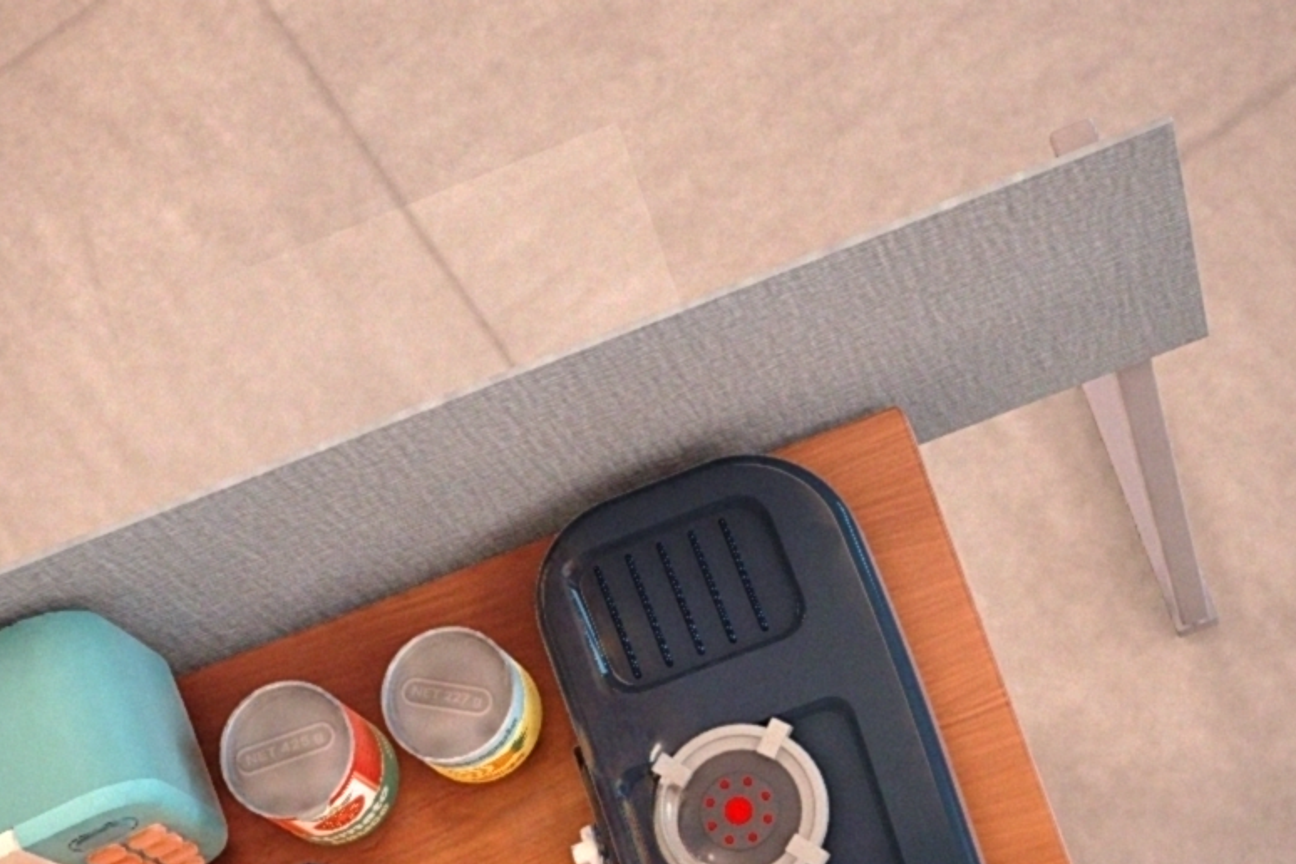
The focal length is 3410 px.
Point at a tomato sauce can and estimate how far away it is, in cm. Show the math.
Location: (267, 766)
Edges: (277, 823), (342, 703)
Apparent span = sqrt((342 - 277)**2 + (823 - 703)**2) = 136 px
Physical span ~ 6.4 cm
Distance = focal length * physical span / apparent span = 3410 * 6.4 / 136 = 160.5 cm
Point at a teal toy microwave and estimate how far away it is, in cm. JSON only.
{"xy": [30, 796], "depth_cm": 154.6}
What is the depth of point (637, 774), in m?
1.59
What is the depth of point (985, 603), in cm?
235.5
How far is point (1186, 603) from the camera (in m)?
2.24
